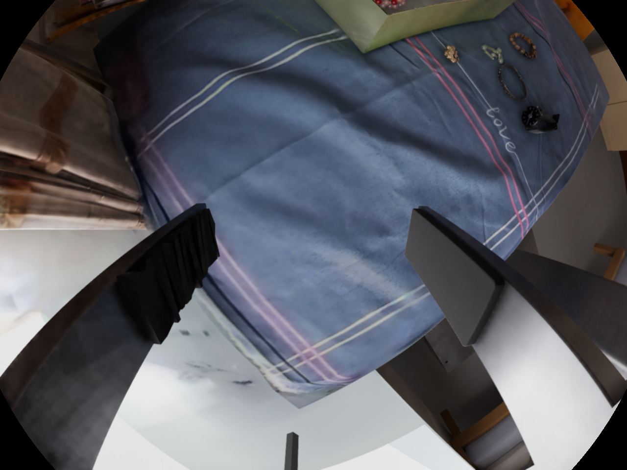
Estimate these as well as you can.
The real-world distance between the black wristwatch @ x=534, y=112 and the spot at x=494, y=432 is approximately 165.8 centimeters.
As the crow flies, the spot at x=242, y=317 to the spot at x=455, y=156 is 29.9 centimeters.
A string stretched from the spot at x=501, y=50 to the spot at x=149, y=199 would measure 53.0 centimeters.
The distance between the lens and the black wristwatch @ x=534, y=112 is 19.7 centimeters.
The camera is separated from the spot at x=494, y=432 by 78.5 centimeters.
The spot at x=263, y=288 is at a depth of 24.8 centimeters.
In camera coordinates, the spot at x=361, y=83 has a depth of 21.8 centimeters.
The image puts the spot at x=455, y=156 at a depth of 22.7 centimeters.
